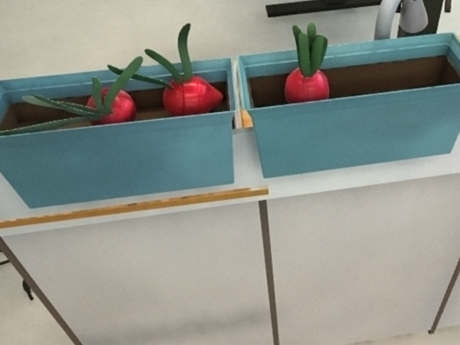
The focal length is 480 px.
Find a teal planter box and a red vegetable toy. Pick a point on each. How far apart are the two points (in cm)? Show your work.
Teal planter box: pixel (410, 92), depth ≈ 49.6 cm
Red vegetable toy: pixel (297, 89), depth ≈ 51.0 cm
Difference in the image plane ≈ 11.7 cm
Depth difference = 51.0 - 49.6 = 1.4 cm
Straight-line distance = √(difference in the image plane² + depth difference²) = √(11.7² + 1.4²) = 11.8 cm
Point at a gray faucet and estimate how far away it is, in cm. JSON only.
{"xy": [387, 11], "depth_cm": 56.1}
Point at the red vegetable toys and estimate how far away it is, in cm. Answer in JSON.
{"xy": [201, 101], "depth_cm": 51.3}
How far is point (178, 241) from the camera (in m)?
0.679
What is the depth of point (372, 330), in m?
0.989
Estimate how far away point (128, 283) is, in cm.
73.2
